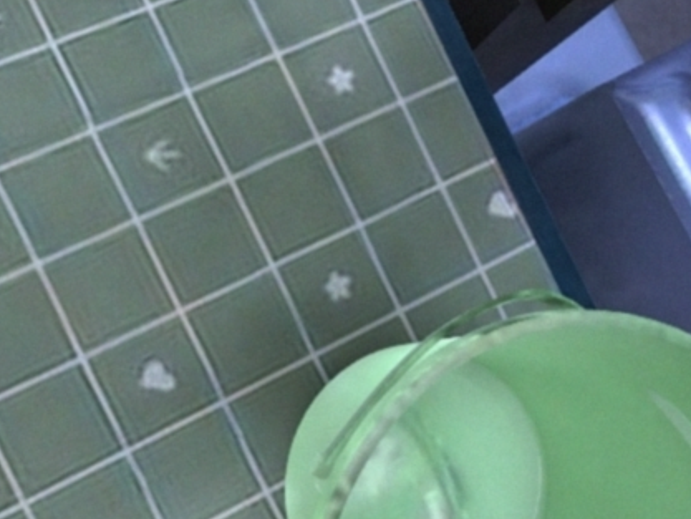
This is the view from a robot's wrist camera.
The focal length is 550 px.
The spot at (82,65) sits 0.25 m from the camera.
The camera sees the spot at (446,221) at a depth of 0.29 m.
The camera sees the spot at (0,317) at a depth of 0.23 m.
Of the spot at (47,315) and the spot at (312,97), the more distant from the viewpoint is the spot at (312,97).
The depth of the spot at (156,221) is 0.26 m.
